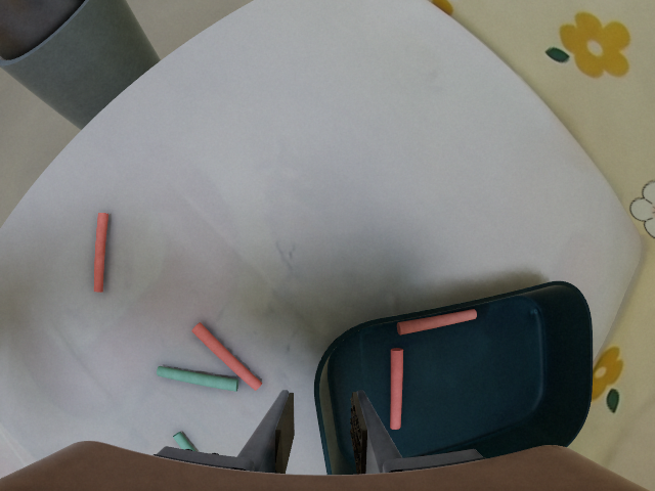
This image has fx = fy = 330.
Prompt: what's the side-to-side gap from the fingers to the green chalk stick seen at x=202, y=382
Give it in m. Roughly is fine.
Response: 0.10 metres left

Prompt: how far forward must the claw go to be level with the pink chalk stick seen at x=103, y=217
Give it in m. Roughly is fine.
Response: 0.09 metres

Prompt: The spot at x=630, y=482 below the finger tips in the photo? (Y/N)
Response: Y

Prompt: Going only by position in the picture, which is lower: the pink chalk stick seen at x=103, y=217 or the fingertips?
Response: the fingertips

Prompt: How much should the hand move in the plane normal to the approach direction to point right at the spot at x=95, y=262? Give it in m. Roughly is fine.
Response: 0.21 metres left and 0.08 metres up

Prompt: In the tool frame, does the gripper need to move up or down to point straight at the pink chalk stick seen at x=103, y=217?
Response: up

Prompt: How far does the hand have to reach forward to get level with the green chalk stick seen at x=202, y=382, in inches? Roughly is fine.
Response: 4 inches

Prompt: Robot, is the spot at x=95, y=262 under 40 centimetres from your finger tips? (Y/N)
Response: Y

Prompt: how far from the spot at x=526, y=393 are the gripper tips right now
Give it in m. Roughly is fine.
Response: 0.24 metres

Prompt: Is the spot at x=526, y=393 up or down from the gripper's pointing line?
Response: down

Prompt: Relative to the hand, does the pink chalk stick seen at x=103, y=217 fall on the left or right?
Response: left

